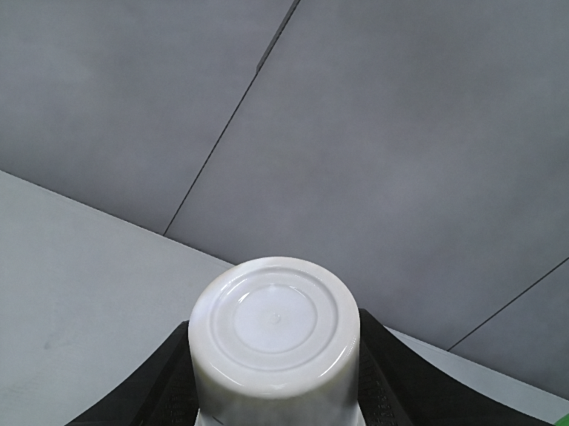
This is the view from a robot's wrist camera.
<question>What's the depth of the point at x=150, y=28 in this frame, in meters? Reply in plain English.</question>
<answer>That's 0.254 meters.</answer>
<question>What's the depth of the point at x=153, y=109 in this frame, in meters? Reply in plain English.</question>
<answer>That's 0.285 meters.</answer>
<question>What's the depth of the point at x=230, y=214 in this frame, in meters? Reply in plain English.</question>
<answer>That's 0.349 meters.</answer>
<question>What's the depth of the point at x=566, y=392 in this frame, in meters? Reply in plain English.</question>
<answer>That's 0.582 meters.</answer>
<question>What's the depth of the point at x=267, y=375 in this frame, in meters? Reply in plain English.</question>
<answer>That's 0.085 meters.</answer>
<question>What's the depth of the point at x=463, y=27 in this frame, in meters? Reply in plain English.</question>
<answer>That's 0.271 meters.</answer>
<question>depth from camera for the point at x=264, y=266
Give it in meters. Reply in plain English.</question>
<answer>About 0.116 meters.</answer>
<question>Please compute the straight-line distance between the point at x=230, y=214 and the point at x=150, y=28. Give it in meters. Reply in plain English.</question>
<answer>About 0.167 meters apart.</answer>
